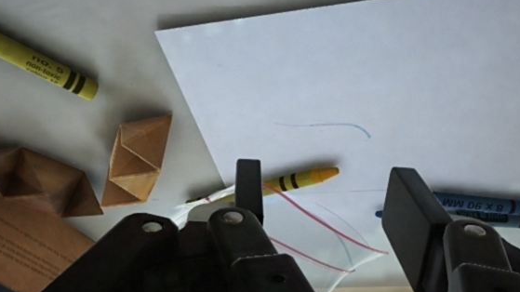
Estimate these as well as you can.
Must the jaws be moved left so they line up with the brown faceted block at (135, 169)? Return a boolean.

True

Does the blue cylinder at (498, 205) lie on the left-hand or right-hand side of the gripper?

Right!

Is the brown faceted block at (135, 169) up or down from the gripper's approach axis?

It's down.

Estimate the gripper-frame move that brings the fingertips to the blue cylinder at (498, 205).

In the end effector's own frame, reaching the blue cylinder at (498, 205) takes a move of 110 millimetres to the right, 57 millimetres down and 97 millimetres forward.

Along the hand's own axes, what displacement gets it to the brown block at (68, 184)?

Move the gripper 115 millimetres to the left, 45 millimetres down and 91 millimetres forward.

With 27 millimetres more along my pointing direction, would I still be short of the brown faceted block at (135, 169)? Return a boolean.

True

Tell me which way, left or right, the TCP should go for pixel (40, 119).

That's left.

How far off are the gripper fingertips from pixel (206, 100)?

I estimate 76 millimetres.

